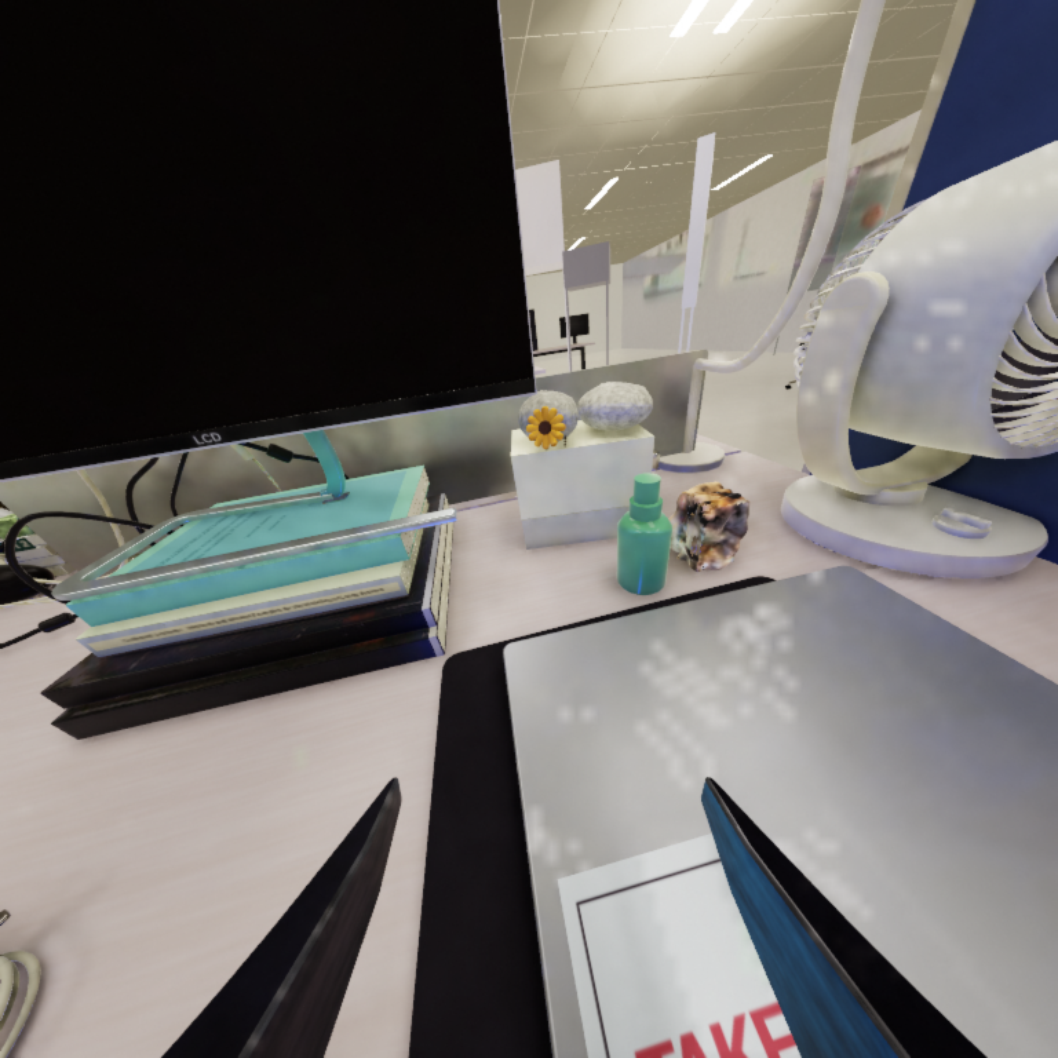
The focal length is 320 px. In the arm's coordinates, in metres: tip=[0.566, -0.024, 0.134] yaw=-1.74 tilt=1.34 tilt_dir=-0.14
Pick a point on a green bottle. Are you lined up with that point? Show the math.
Green bottle: at (642, 557)
Going straight down, the gripper lands at: (569, 882)
Error right in the image ≈ 0.088 m
Error up in the image ≈ 0.188 m
Image right, in the arm's axes = (cos(yaw), sin(yaw)) = (cos(-1.74), sin(-1.74)) = (-0.168, -0.986)
Image up, in the arm's axes = (-sin(yaw), cos(yaw)) = (0.986, -0.168)
Move = error right × image right + error up × image up = 0.088 × (-0.168, -0.986) + 0.188 × (0.986, -0.168) = (0.171, -0.118) m
Goal = tip + move = (0.566, -0.024) + (0.171, -0.118) = (0.737, -0.142) m
Length of the move = √(0.171² + (-0.118)²) = 0.208 m
Lined up (within 0.02 m)? 0.208 ≥ 0.02, so no
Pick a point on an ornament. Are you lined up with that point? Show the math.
Ornament: at (558, 418)
Going straight down, the gripper lands at: (569, 882)
Error right in the image ≈ 0.029 m, ignoring height (the point only appears left of the landing spot because of the viewpoint)
Error up in the image ≈ 0.260 m
Image right, in the arm's axes = (cos(yaw), sin(yaw)) = (cos(-1.74), sin(-1.74)) = (-0.168, -0.986)
Image up, in the arm's axes = (-sin(yaw), cos(yaw)) = (0.986, -0.168)
Move = error right × image right + error up × image up = 0.029 × (-0.168, -0.986) + 0.260 × (0.986, -0.168) = (0.251, -0.072) m
Goal = tip + move = (0.566, -0.024) + (0.251, -0.072) = (0.817, -0.096) m
Length of the move = √(0.251² + (-0.072)²) = 0.261 m
Lined up (within 0.02 m)? 0.261 ≥ 0.02, so no
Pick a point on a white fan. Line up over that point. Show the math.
White fan: at (960, 305)
Going straight down, the gripper lands at: (569, 882)
Error right in the image ≈ 0.281 m
Error up in the image ≈ 0.205 m
Image right, in the arm's axes = (cos(yaw), sin(yaw)) = (cos(-1.74), sin(-1.74)) = (-0.168, -0.986)
Image up, in the arm's axes = (-sin(yaw), cos(yaw)) = (0.986, -0.168)
Move = error right × image right + error up × image up = 0.281 × (-0.168, -0.986) + 0.205 × (0.986, -0.168) = (0.155, -0.312) m
Goal = tip + move = (0.566, -0.024) + (0.155, -0.312) = (0.721, -0.336) m
Length of the move = √(0.155² + (-0.312)²) = 0.348 m
Lined up to begin with (within 0.02 m)? 0.348 ≥ 0.02, so no
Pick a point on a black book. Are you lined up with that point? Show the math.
Black book: at (76, 728)
Going straight down, the gripper lands at: (569, 882)
Error right in the image ≈ -0.371 m
Error up in the image ≈ 0.094 m
Image right, in the arm's axes = (cos(yaw), sin(yaw)) = (cos(-1.74), sin(-1.74)) = (-0.168, -0.986)
Image up, in the arm's axes = (-sin(yaw), cos(yaw)) = (0.986, -0.168)
Move = error right × image right + error up × image up = -0.371 × (-0.168, -0.986) + 0.094 × (0.986, -0.168) = (0.155, 0.350) m
Goal = tip + move = (0.566, -0.024) + (0.155, 0.350) = (0.721, 0.326) m
Length of the move = √(0.155² + 0.350²) = 0.383 m
Lined up (within 0.02 m)? 0.383 ≥ 0.02, so no
